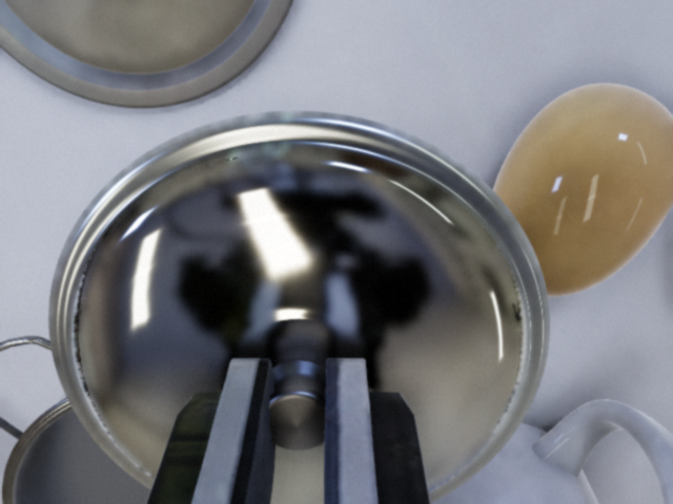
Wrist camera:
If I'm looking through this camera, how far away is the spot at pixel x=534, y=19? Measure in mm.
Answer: 176 mm
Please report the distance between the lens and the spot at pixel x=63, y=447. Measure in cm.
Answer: 19 cm
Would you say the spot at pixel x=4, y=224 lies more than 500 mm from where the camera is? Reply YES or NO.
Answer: NO
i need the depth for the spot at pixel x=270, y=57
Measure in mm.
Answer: 180 mm
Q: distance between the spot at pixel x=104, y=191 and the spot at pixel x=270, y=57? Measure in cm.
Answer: 9 cm
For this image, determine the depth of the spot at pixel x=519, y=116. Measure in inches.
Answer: 7 in
